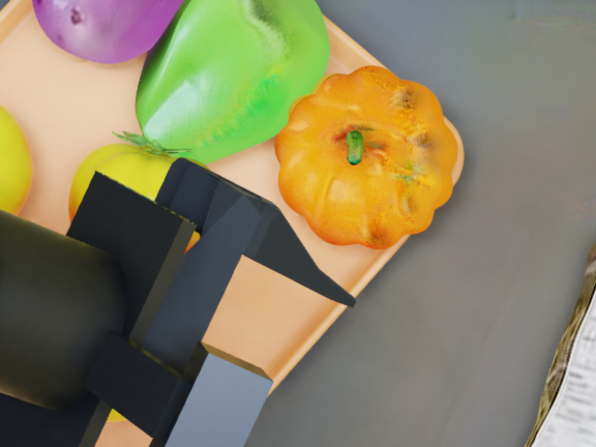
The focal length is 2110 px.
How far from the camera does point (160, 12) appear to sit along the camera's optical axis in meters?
0.988

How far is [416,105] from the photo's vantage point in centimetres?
96.0

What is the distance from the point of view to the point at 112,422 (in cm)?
100.6

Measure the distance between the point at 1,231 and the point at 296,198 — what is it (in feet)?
1.003

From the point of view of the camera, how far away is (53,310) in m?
0.680

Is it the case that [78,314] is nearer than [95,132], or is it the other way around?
[78,314]

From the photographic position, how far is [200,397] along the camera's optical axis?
63.5 cm

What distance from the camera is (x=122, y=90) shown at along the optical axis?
1.027 meters

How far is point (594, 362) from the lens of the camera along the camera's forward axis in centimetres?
96.0

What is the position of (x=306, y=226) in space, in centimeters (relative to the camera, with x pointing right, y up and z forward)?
(0.4, -0.1, 101.8)

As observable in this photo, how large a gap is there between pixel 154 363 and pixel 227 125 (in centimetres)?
33.0

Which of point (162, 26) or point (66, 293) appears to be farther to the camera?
point (162, 26)

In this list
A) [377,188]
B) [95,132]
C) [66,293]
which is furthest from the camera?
[95,132]

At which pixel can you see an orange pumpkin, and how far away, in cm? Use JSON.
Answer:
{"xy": [371, 151], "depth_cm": 95.5}

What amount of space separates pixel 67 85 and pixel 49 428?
1.136 ft

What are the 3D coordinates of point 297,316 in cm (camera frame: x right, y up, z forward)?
(0.0, -4.4, 101.2)

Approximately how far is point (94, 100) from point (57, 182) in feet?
0.144

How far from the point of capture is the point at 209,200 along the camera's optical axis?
0.724 metres
